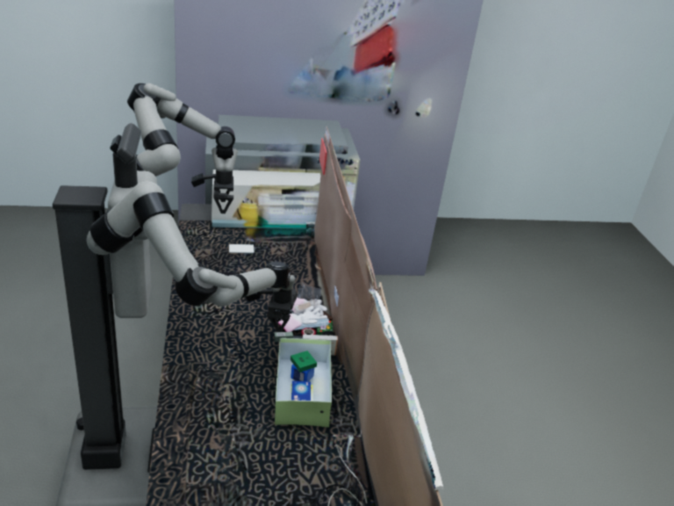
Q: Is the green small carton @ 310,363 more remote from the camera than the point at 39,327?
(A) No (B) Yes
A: (A) No
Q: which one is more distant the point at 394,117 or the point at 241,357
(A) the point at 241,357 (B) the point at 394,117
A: (B) the point at 394,117
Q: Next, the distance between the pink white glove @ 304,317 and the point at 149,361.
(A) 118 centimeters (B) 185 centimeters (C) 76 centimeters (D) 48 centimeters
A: (A) 118 centimeters
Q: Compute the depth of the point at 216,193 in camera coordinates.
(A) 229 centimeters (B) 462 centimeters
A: (A) 229 centimeters
